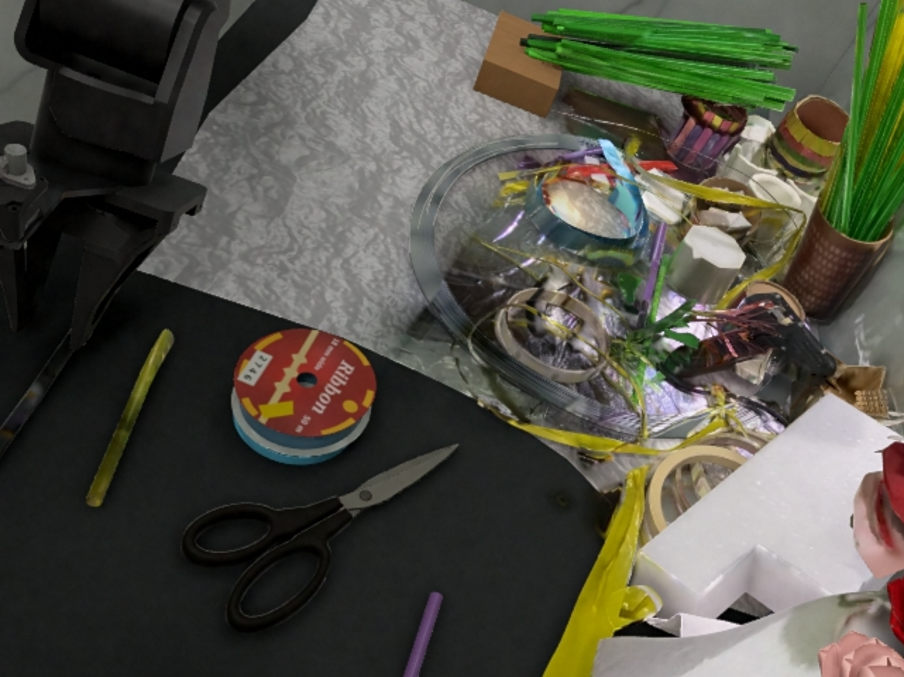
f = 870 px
Give me the width of the ribbon spool seen at <296, 416>, please. I need it in cm.
8.1 cm
Would you say the ribbon spool seen at <296, 416> or the tape ring seen at <570, 303> is farther from the camera?
Probably the tape ring.
How far apart are the ribbon spool seen at <296, 416> and the tape ring seen at <570, 303> in real space, point to point (cm)?
~25.8 cm
